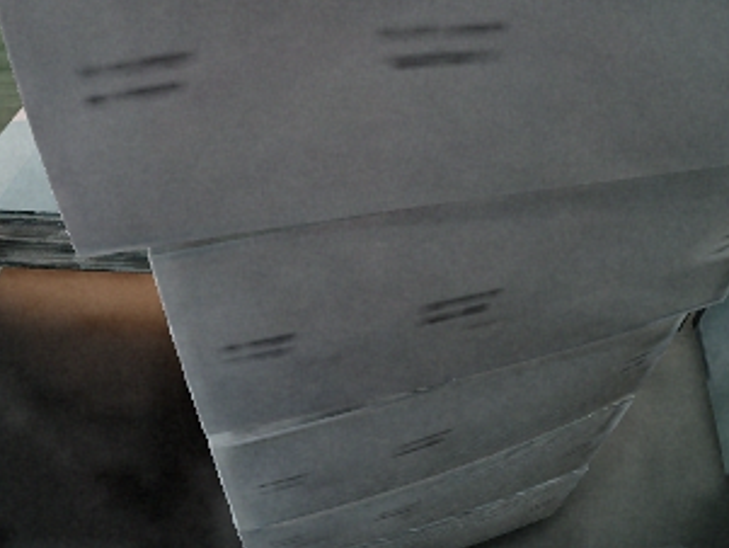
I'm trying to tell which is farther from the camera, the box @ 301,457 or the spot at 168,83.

the box @ 301,457

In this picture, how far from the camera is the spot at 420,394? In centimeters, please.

roughly 16.1 cm

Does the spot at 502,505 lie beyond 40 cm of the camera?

no

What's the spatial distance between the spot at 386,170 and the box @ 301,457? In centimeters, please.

roughly 9.6 cm

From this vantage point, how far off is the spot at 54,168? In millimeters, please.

roughly 82 mm

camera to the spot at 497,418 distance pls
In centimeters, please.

roughly 19.3 cm

